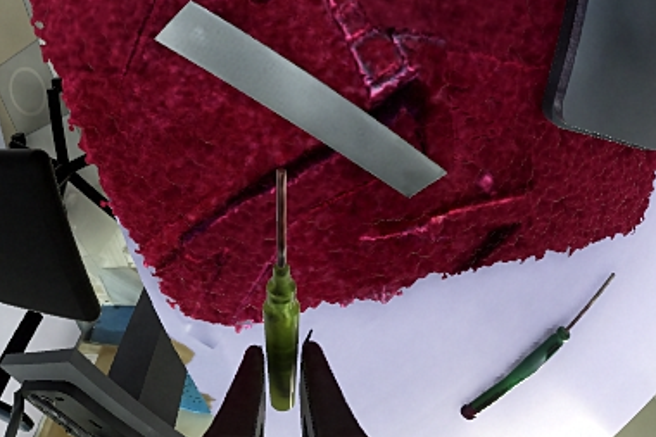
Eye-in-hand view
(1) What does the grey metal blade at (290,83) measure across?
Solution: 16 millimetres
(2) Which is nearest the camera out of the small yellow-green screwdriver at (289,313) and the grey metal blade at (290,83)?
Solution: The small yellow-green screwdriver
